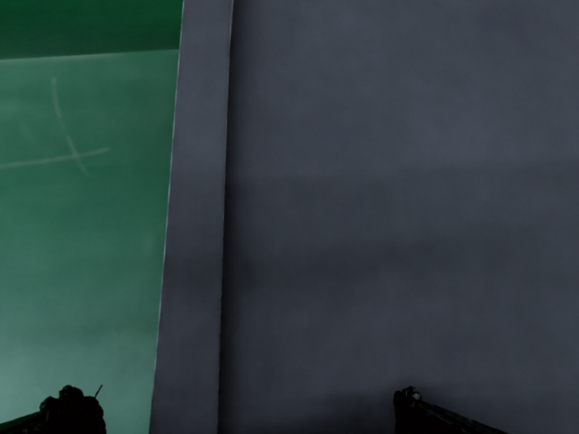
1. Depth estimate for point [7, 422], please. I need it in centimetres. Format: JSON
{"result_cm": 6.8}
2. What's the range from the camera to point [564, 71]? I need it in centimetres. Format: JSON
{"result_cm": 12.6}
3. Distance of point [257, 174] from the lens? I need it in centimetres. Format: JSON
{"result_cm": 11.2}
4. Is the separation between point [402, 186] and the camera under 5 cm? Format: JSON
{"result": false}
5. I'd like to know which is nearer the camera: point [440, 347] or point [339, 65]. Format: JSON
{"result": "point [440, 347]"}
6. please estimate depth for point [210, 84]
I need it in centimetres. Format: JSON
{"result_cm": 10.8}
